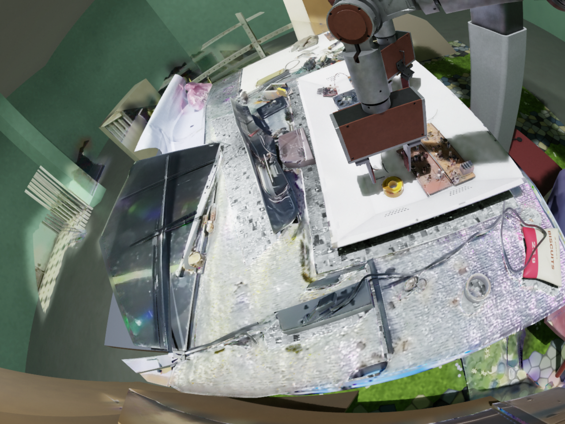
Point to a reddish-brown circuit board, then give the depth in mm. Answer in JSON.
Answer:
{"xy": [419, 163], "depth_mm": 510}

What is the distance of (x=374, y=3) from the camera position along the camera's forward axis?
233 mm

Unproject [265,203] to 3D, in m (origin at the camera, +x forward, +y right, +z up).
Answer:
(0.578, -0.038, 0.019)

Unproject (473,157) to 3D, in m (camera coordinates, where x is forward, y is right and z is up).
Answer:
(0.440, 0.418, 0.118)

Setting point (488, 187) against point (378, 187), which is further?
point (378, 187)

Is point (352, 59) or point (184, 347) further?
point (184, 347)

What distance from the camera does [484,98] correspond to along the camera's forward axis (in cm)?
56.9

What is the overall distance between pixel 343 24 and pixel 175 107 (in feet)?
4.42

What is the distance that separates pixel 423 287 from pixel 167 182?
0.83 meters

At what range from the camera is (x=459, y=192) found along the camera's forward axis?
0.42 m

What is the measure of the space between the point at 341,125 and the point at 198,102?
1.16 m

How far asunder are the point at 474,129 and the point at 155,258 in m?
0.90

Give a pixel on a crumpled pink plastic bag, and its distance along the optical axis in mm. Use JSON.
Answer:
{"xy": [198, 97], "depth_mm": 1274}

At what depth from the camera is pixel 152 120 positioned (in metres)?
1.09

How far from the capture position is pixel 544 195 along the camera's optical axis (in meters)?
0.60

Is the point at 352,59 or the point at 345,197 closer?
the point at 352,59

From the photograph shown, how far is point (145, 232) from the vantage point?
73.1 centimetres

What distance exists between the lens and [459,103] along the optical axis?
1.619ft

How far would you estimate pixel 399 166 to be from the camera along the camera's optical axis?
538 millimetres
